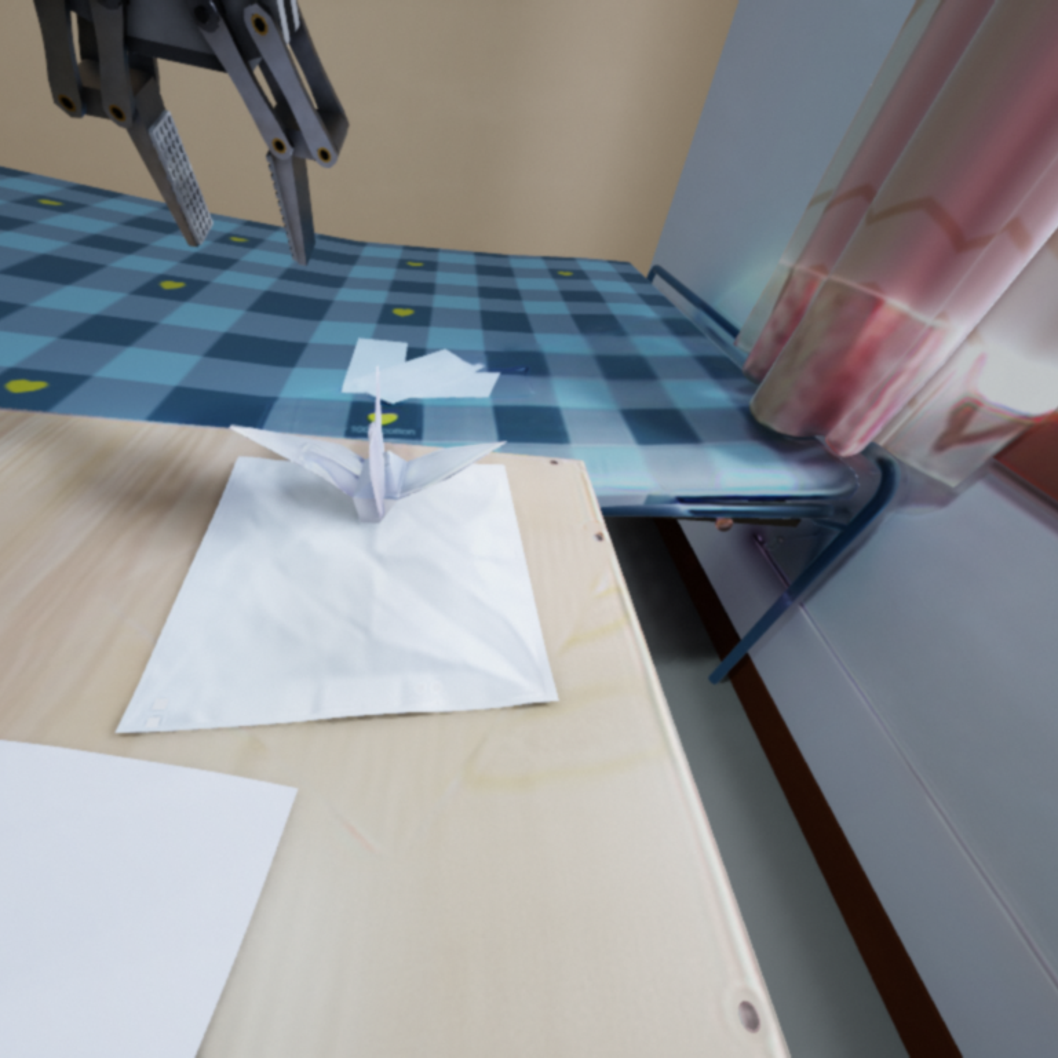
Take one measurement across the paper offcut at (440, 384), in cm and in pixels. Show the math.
Physical span ≈ 14.8 cm
Edge pixels: (405, 384), (494, 384)
Span in pixels = 494 - 405 = 89 px
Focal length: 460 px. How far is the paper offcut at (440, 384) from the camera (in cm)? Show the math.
Distance = focal length × physical span / span in pixels = 460 × 14.8 / 89 = 76.5 cm
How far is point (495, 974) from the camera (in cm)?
17.0
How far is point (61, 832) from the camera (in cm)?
17.7
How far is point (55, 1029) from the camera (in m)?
0.143
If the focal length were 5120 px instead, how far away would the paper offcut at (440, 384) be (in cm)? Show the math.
Distance = focal length × physical span / span in pixels = 5120 × 14.8 / 89 = 851.4 cm
